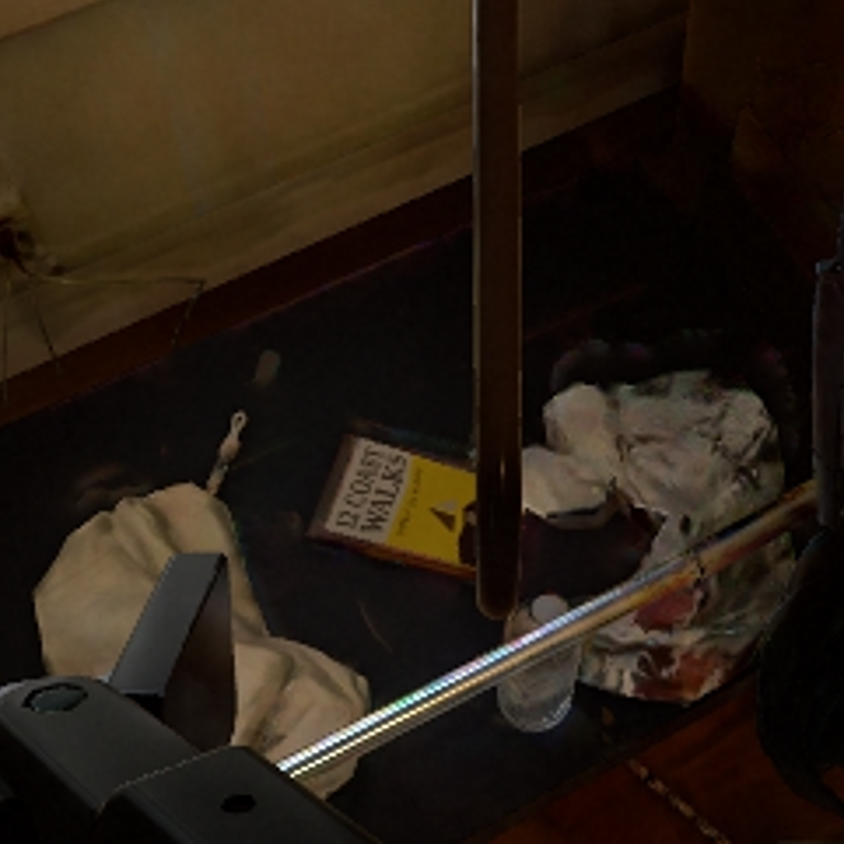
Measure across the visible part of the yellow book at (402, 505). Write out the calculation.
Real size ≈ 11.1 cm
Edge pixels: (390, 560), (415, 448)
Size in pixels = √((415 − 390)² + (560 − 448)²) = 115 px
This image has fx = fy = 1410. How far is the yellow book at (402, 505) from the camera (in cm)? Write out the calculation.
Distance from the camera = focal length × real size / size in pixels = 1410 × 11.1 / 115 = 136.1 cm
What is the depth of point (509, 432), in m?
0.194
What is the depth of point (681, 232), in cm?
149.3
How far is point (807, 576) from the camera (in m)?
0.878
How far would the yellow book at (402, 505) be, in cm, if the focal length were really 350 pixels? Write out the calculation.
Distance from the camera = focal length × real size / size in pixels = 350 × 11.1 / 115 = 33.8 cm
